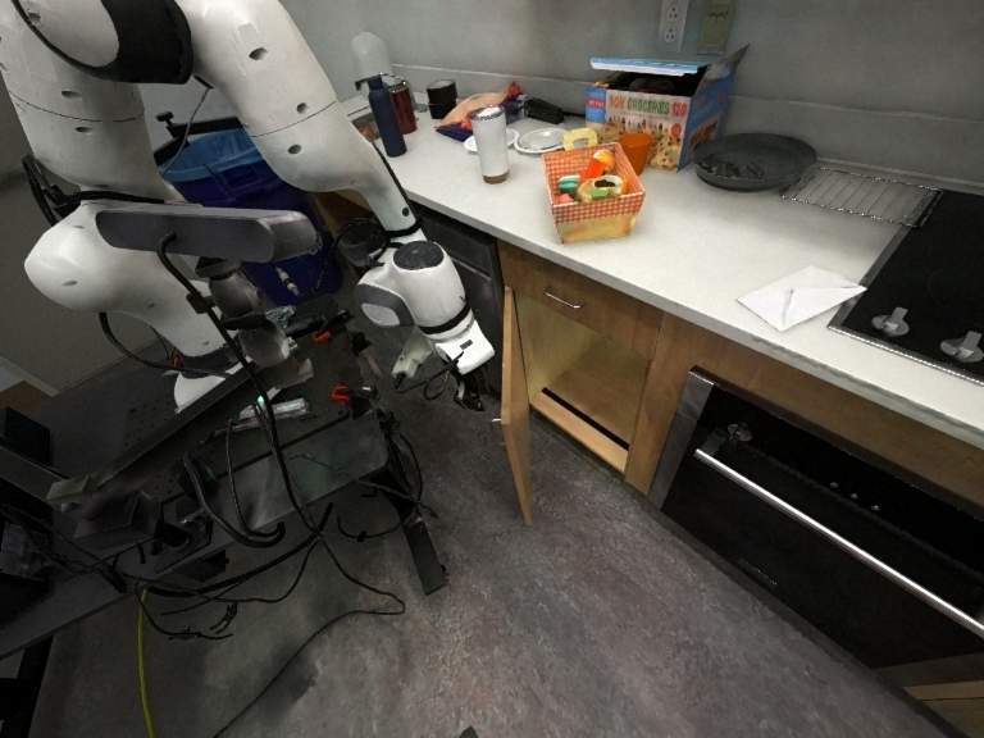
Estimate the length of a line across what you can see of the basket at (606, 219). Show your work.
True span ≈ 17.5 cm
Edges: (548, 192), (636, 176)
Span in the image = sqrt((636 - 548)^2 + (192 - 176)^2) = 89 px
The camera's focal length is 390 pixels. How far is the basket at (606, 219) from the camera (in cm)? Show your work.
Depth = focal length * true span / span in the image = 390 * 17.5 / 89 = 76.7 cm
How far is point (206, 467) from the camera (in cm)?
73.3
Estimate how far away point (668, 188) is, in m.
0.92
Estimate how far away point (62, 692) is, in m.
1.21
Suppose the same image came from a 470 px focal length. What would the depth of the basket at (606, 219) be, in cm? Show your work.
Depth = focal length * true span / span in the image = 470 * 17.5 / 89 = 92.4 cm
